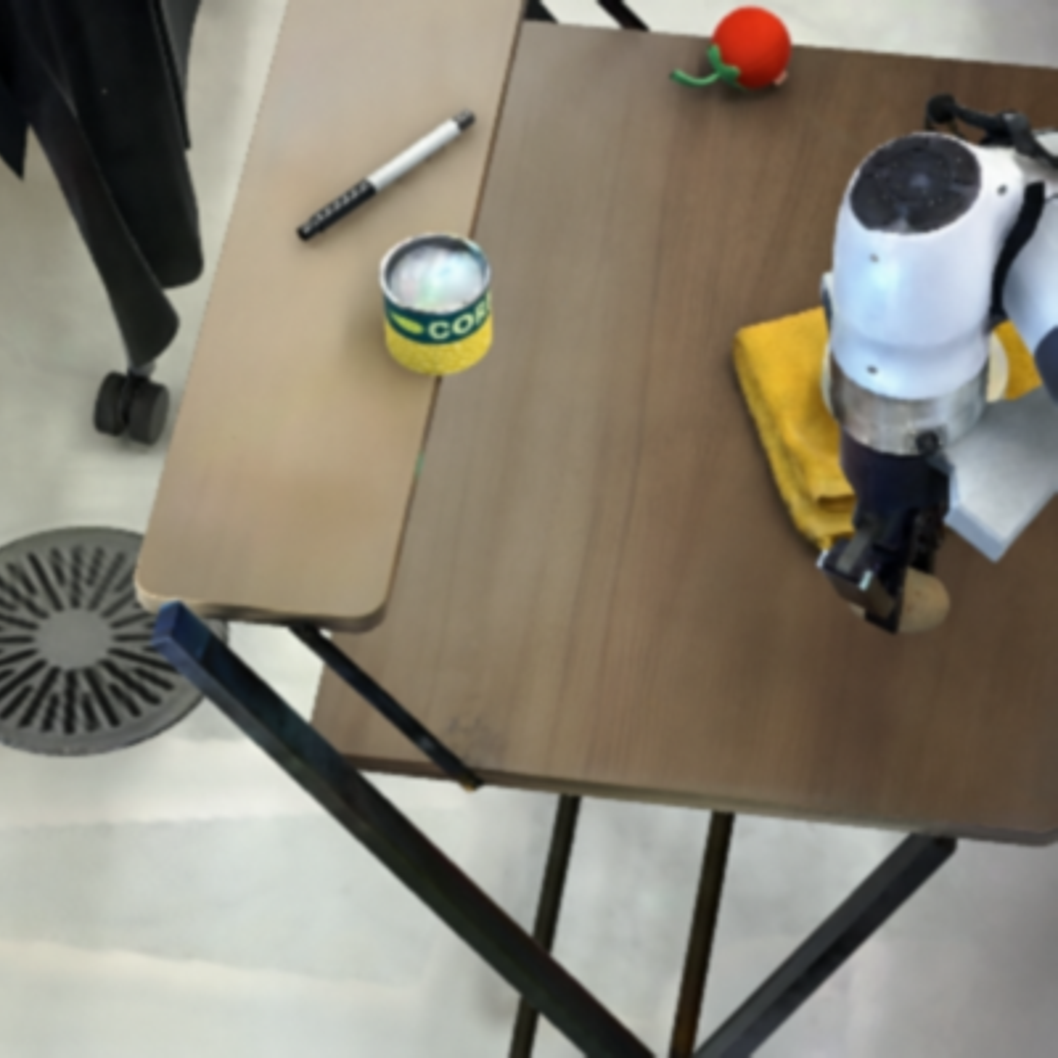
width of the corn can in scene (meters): 0.06
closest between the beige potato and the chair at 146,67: beige potato
